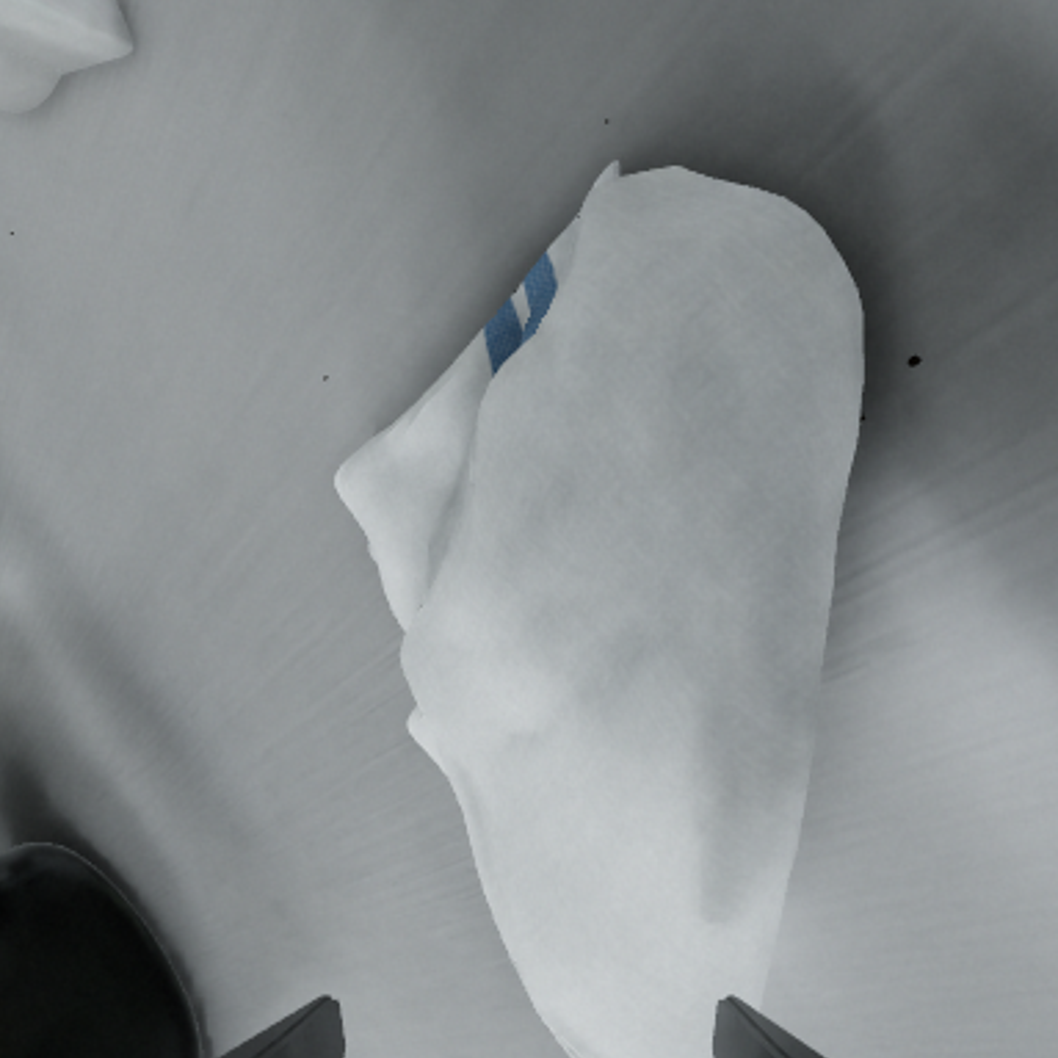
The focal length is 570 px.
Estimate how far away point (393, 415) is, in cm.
18.3
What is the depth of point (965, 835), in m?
0.14
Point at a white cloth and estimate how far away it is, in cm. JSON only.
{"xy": [581, 432], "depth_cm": 9.6}
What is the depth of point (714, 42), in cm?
12.0
